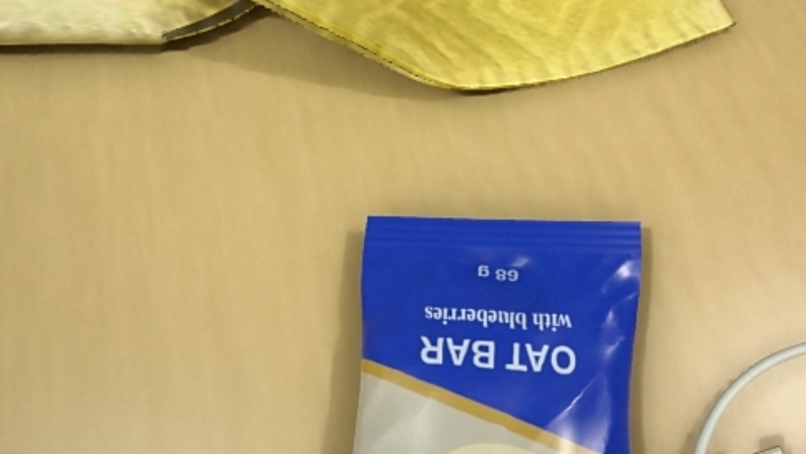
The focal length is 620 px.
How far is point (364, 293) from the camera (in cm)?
15.8
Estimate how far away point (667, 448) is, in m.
0.15
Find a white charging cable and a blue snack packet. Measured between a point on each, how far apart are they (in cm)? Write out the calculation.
White charging cable: at (707, 428), depth ≈ 15.3 cm
Blue snack packet: at (509, 313), depth ≈ 15.0 cm
Gap in the image plane ≈ 5.7 cm
Depth gap = 15.3 - 15.0 = 0.3 cm
Total distance = sqrt(gap in the image plane^2 + depth gap^2) = sqrt(5.7^2 + 0.3^2) = 5.7 cm
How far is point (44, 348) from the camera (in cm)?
16.3
